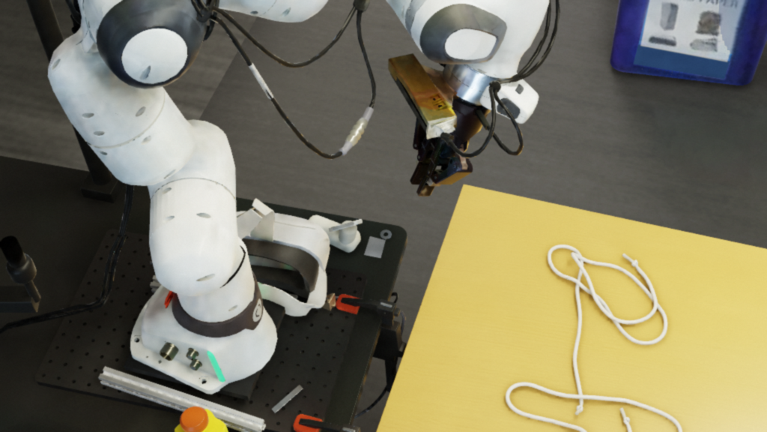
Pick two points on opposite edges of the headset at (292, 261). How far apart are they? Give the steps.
Real size: about 17.3 cm
Edges: (273, 210), (311, 308)
Size in the image = sqrt((311 - 273)^2 + (308 - 210)^2) = 105 px
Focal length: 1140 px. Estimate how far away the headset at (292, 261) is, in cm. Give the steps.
Depth = focal length * real size / size in the image = 1140 * 17.3 / 105 = 187.8 cm
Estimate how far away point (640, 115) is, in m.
3.453
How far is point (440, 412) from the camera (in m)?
1.752
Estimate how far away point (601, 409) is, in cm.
174.4
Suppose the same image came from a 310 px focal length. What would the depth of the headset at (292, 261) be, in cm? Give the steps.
Depth = focal length * real size / size in the image = 310 * 17.3 / 105 = 51.1 cm
